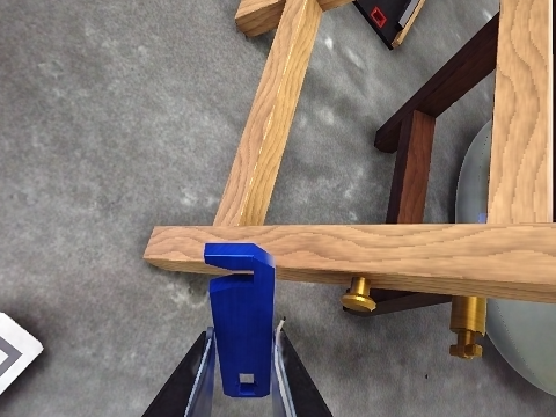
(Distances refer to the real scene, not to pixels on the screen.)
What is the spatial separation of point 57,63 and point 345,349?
218 mm

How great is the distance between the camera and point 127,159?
20.3 cm

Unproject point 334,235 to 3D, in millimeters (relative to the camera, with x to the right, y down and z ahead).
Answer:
(18, 9, 141)

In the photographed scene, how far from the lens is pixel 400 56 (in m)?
0.352

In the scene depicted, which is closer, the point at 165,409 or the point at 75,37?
the point at 165,409

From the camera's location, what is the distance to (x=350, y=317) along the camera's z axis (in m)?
0.267

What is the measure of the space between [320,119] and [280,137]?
0.317 ft

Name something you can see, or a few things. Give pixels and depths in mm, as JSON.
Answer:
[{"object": "stay", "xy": [233, 324], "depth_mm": 114}]

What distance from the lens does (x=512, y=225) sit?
0.113 metres

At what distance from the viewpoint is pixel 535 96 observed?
0.417ft

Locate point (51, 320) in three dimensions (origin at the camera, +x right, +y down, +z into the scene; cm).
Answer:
(-9.3, 4.6, 17.1)

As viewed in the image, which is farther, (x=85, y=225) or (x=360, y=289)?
(x=85, y=225)

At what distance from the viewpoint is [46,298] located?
0.172 m

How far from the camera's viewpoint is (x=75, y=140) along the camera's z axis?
190 millimetres

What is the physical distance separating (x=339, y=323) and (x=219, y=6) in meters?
0.203

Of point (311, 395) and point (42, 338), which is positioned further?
point (42, 338)

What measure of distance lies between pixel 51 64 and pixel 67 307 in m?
0.109

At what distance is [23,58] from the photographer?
18.4 cm
